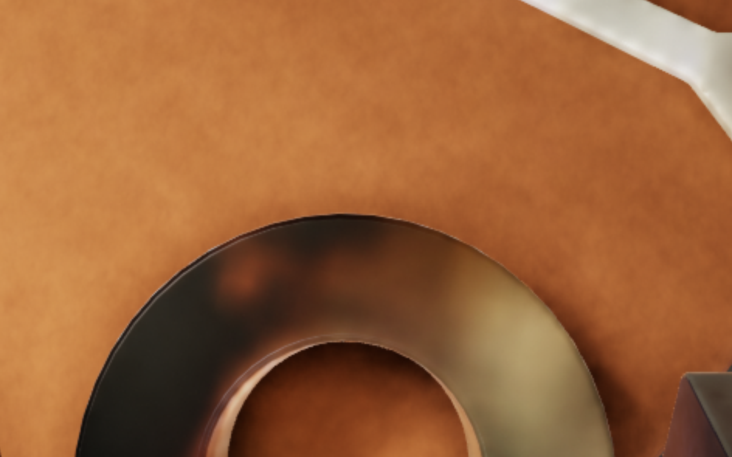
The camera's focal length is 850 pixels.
what depth is pixel <557, 54> at
In centimetres, please. Tell me briefly.
Answer:
In this image, the depth of pixel <557, 54> is roughly 12.7 cm.
please estimate depth for pixel <538, 195>
In centimetres, please. Tell me briefly.
Answer:
Along the camera's viewing axis, pixel <538, 195> is 12.4 cm out.
How far does the camera sit from pixel <211, 330>? In centimetres, please. Tell me briefly.
Answer:
Pixel <211, 330> has a depth from the camera of 10.3 cm.
